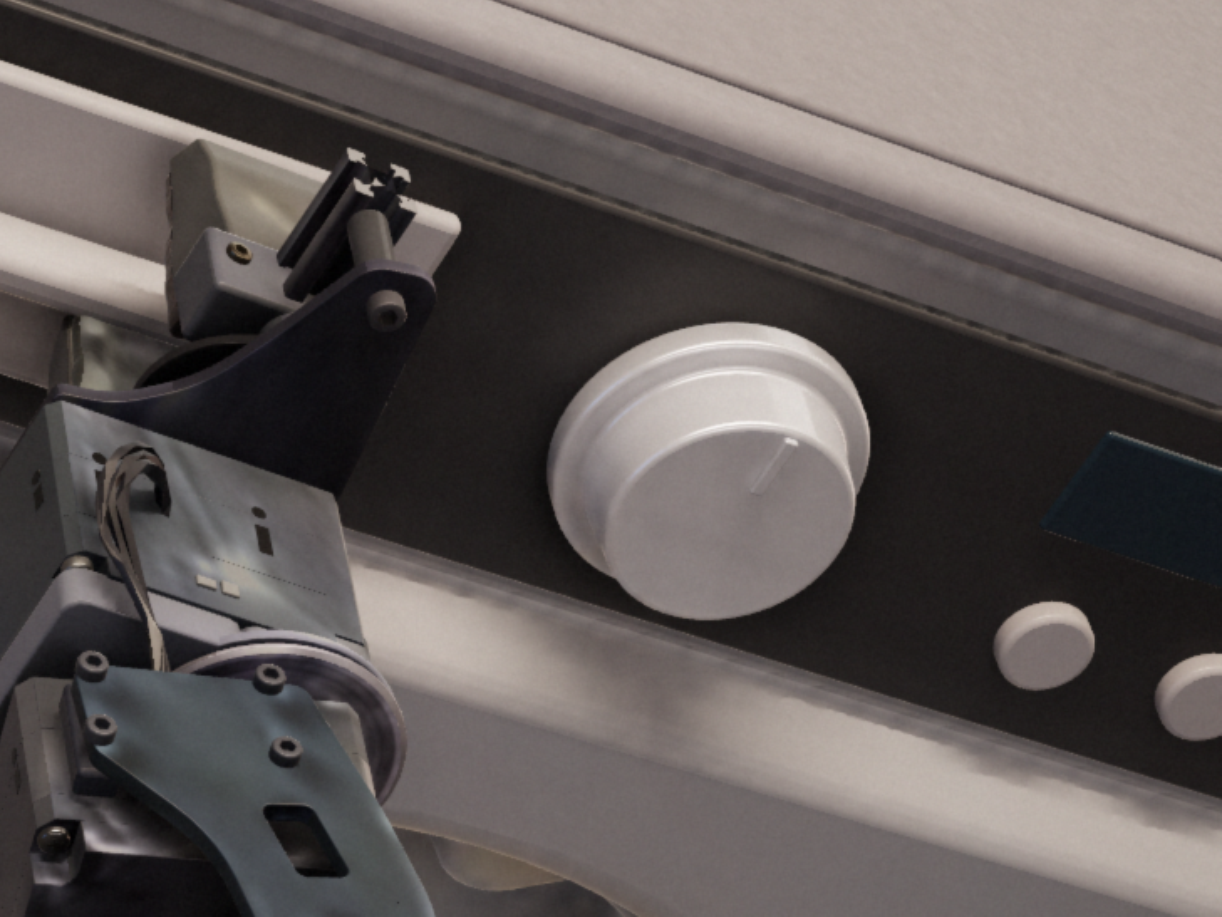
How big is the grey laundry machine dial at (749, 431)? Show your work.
Actual size ≈ 4.7 cm
Opposite edges: (607, 574), (828, 353)
Size in pixels = √((828 − 607)² + (574 − 353)²) = 313 px
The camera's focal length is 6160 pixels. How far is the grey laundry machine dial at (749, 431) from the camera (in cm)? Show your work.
Distance from the camera = focal length × actual size / size in pixels = 6160 × 4.7 / 313 = 92.5 cm
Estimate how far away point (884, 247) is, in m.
0.934
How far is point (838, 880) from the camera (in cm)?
99.3
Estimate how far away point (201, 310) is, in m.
0.836
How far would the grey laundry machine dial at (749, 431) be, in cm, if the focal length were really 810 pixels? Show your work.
Distance from the camera = focal length × actual size / size in pixels = 810 × 4.7 / 313 = 12.2 cm
